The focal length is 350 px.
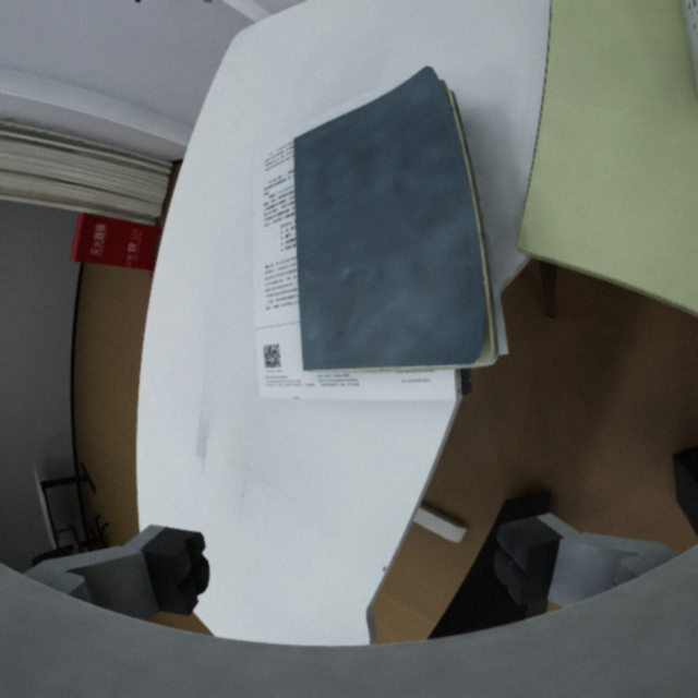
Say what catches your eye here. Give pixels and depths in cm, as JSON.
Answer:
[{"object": "dark blue gray book", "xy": [424, 300], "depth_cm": 21.6}]

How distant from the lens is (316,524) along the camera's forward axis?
0.353 m

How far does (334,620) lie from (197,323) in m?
0.438

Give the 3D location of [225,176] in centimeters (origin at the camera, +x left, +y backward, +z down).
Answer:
(17.9, -44.8, -25.0)

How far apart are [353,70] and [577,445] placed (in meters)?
0.945

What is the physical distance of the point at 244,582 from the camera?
43.7cm

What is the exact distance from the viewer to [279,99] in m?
0.389

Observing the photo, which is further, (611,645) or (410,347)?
(410,347)

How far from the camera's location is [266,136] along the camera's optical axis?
0.399 meters

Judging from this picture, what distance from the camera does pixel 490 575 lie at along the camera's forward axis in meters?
0.525

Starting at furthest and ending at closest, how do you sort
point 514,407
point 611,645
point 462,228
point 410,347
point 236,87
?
point 514,407
point 236,87
point 410,347
point 462,228
point 611,645

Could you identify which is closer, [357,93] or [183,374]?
[357,93]

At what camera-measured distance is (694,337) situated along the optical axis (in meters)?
0.588

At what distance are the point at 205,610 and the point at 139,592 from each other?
697mm

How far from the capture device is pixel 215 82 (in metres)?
0.493

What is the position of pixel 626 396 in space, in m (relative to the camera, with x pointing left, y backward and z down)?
(-0.707, -0.701, 0.121)

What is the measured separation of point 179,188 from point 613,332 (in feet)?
3.344

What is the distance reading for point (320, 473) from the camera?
1.144 ft
